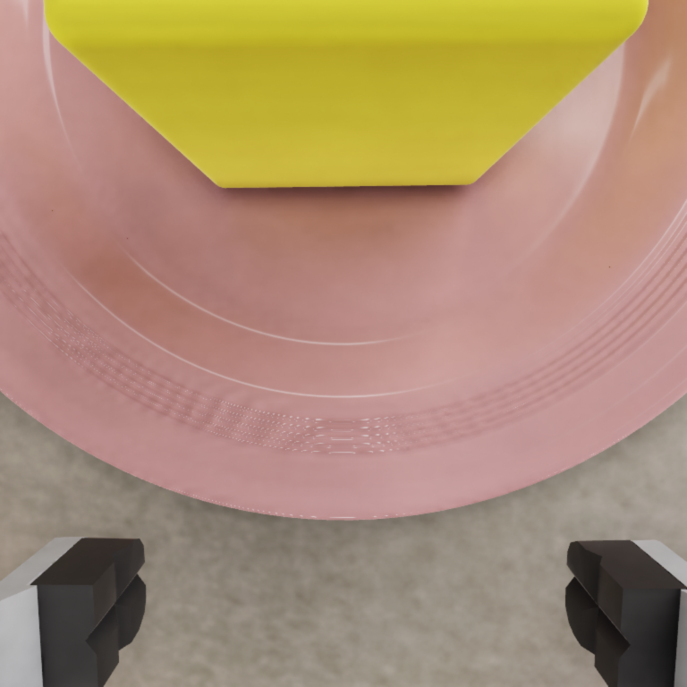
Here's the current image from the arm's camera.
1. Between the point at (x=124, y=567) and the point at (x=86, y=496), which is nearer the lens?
The point at (x=124, y=567), it seems.
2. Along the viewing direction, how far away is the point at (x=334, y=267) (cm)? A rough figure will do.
Roughly 11 centimeters from the viewpoint.
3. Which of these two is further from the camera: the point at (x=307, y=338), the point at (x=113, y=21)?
I'd go with the point at (x=307, y=338).
